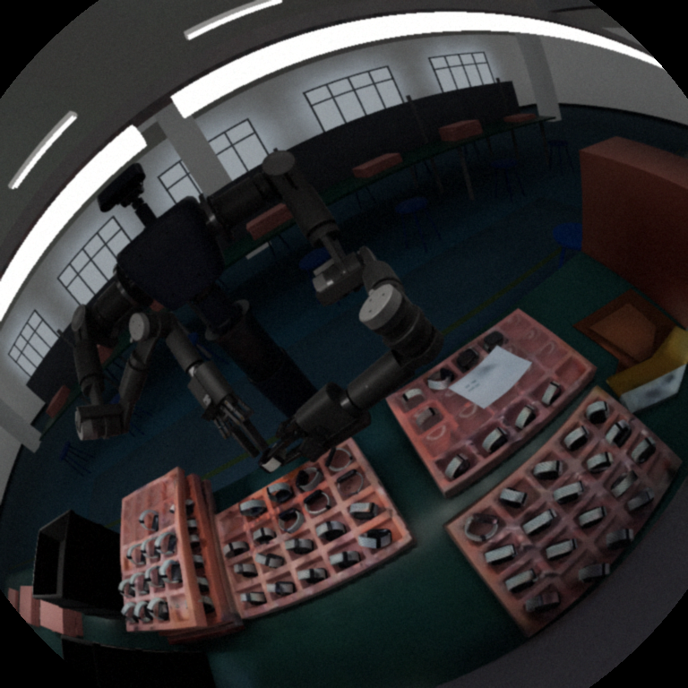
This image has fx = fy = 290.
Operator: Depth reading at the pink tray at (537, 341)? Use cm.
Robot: 65.2 centimetres
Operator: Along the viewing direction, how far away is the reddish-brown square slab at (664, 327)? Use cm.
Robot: 47.8 centimetres
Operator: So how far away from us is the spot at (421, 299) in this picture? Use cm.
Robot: 217.1 centimetres
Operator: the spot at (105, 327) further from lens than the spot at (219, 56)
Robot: yes
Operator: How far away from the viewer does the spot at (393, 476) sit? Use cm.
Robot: 63.3 centimetres
